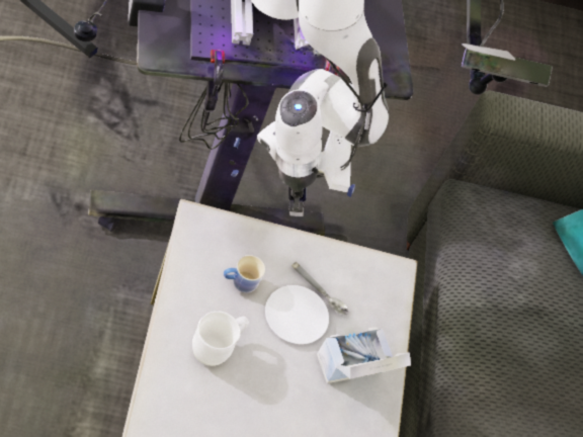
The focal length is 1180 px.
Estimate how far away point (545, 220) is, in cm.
281.5
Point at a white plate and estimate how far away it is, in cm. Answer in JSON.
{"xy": [296, 319], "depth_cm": 254.8}
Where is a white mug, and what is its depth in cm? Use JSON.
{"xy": [217, 326], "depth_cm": 246.7}
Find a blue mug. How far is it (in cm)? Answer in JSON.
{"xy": [246, 265], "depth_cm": 256.4}
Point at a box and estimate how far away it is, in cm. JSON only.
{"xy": [330, 372], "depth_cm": 245.7}
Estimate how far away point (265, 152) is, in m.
3.330
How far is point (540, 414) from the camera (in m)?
2.540
